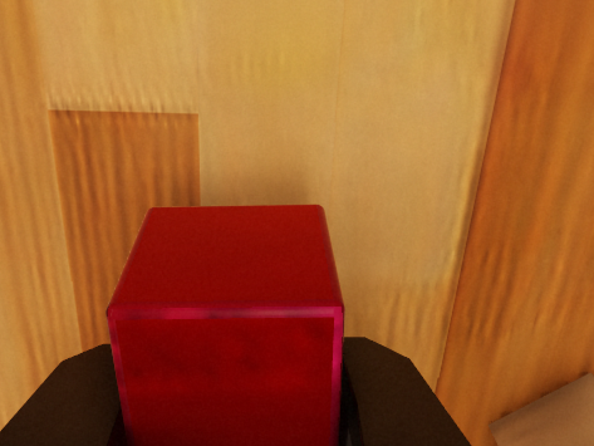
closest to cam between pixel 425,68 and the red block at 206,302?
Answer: the red block at 206,302
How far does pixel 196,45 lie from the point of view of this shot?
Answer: 11.3 centimetres
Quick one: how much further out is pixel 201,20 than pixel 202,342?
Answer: 3.8 centimetres
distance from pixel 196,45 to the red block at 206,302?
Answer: 6.2 centimetres
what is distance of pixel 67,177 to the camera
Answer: 12.5 centimetres
